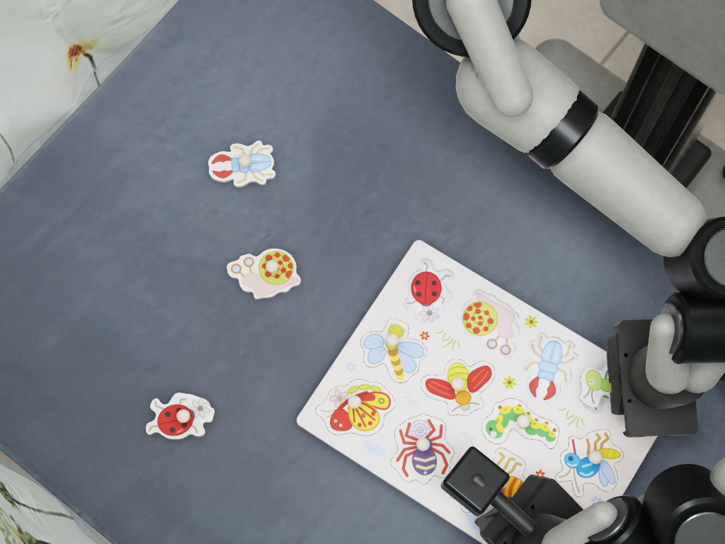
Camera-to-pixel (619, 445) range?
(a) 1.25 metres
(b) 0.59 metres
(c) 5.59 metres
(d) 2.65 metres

(a) 1.25 metres

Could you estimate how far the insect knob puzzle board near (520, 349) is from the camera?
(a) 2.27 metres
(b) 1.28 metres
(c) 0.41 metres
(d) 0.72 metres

(b) 1.28 metres

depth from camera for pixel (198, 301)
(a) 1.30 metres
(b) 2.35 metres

(a) 1.30 metres

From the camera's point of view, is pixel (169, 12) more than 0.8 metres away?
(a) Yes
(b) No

(a) Yes

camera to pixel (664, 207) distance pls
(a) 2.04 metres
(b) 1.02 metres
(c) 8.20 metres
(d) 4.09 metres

(b) 1.02 metres

